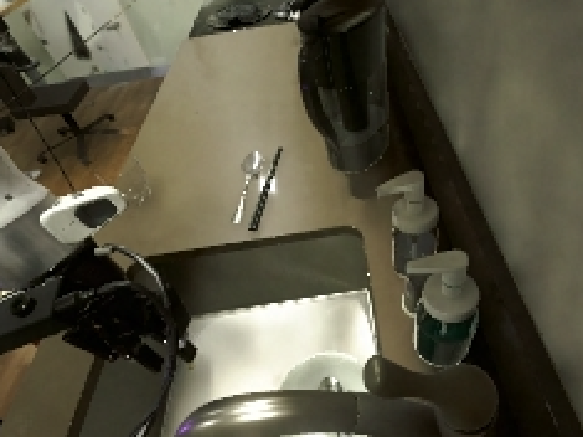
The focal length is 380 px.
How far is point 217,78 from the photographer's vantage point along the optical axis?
117.2 cm

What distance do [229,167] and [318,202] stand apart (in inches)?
9.16

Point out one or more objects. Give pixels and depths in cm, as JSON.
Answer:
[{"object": "faucet", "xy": [241, 425], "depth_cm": 25.5}]

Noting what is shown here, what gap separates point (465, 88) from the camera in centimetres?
46.7

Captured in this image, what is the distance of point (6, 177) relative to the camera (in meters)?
0.374

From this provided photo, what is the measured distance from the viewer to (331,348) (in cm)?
67.3

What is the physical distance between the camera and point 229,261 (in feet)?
2.327

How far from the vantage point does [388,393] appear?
0.210m

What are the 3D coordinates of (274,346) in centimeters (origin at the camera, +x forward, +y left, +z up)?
(71.0, 1.7, -25.3)

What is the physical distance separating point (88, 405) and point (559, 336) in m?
0.573

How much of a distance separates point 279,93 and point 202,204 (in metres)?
0.416

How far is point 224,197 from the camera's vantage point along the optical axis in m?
0.767

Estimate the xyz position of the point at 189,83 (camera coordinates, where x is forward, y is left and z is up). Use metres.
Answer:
(1.183, 0.240, 0.346)

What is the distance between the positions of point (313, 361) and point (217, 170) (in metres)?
0.439

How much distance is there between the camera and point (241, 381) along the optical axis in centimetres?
67.9
